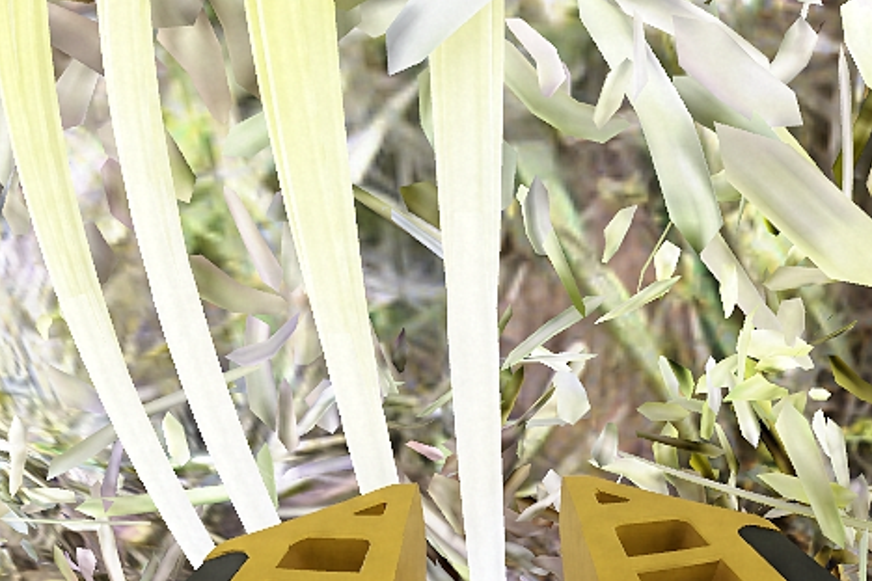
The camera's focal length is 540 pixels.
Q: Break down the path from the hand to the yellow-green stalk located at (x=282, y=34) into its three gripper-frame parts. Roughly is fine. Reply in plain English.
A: My fingers reach the yellow-green stalk located at (x=282, y=34) once I move 3 cm to the left, 8 cm up and 1 cm forward.
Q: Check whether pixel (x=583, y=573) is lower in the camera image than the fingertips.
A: Yes.
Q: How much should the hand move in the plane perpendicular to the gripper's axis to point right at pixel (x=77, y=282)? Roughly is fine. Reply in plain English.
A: For the TCP to aim directly at pixel (x=77, y=282), the required in-plane correction is 7 cm to the left and 4 cm up.
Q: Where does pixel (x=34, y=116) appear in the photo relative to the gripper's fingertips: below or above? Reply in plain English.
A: Pixel (x=34, y=116) appears above the gripper's fingertips in the photo.
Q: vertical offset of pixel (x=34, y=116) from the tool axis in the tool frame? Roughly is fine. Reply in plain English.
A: Looking through the wrist camera, the vertical separation between the gripper's forward line and pixel (x=34, y=116) is 7 cm up.
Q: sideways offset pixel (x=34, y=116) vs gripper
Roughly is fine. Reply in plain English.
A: The lateral move that lines the hand up with pixel (x=34, y=116) is 8 cm to the left.
